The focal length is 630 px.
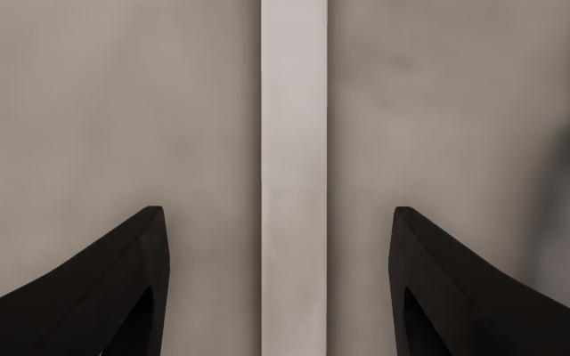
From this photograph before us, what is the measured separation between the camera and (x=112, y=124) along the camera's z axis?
0.138 metres

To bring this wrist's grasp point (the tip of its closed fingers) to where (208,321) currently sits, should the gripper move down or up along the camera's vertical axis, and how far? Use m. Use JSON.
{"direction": "down", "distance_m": 0.022}

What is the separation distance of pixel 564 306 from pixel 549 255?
77 millimetres

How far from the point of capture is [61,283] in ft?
0.242

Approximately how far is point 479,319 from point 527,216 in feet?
0.260

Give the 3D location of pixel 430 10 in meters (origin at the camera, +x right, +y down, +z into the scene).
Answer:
(0.032, -0.037, 0.137)

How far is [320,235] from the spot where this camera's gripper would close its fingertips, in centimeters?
1.7

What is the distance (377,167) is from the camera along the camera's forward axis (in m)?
0.138

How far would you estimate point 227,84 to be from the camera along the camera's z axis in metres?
0.137

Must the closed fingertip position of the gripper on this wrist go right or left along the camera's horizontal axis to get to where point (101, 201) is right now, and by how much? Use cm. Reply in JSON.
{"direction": "left", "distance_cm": 3.9}

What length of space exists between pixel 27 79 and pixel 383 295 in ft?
0.301

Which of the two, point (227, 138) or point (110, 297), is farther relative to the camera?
point (227, 138)

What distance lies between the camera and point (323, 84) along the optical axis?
0.123 meters

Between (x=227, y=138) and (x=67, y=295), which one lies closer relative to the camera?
(x=67, y=295)

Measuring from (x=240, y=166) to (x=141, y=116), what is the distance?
0.024 metres

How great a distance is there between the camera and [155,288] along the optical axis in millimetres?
104

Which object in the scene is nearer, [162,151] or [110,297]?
[110,297]

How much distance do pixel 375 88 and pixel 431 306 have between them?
0.211ft

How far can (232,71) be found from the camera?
0.137 m

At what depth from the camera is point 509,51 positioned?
0.137 metres

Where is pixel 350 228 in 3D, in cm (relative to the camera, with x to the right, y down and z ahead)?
(1.4, 1.1, 13.9)

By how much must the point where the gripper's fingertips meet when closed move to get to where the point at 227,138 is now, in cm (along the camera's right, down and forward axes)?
(-1.2, -1.9, 2.4)

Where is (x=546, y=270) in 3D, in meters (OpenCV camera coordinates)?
(0.058, 0.020, 0.139)

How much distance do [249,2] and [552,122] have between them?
0.071 metres

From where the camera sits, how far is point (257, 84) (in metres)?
0.137
